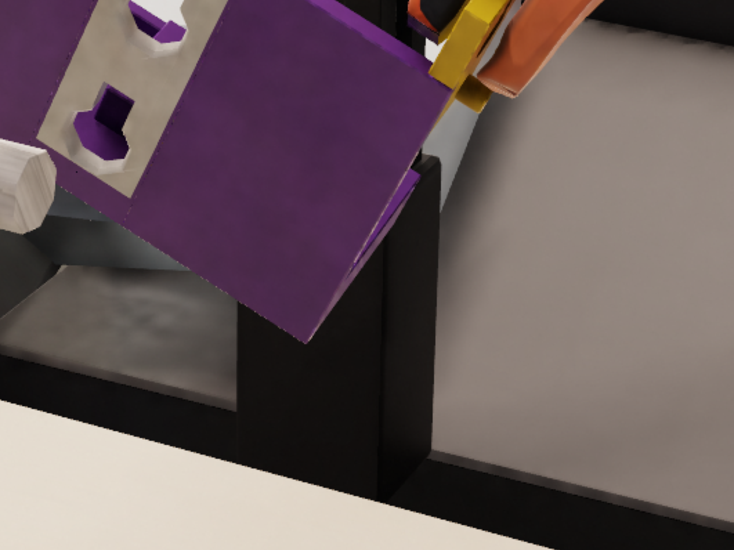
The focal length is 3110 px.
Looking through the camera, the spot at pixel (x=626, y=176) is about 107.0 centimetres away.
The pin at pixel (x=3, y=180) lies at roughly 45.6 centimetres from the camera.
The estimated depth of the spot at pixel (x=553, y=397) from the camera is 92.6 centimetres.
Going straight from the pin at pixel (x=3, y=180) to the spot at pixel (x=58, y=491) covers 24.6 centimetres.
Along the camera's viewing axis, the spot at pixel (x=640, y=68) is 115.8 centimetres out.
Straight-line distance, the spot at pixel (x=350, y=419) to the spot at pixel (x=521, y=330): 12.7 centimetres.
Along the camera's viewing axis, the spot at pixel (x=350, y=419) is 85.1 centimetres out.
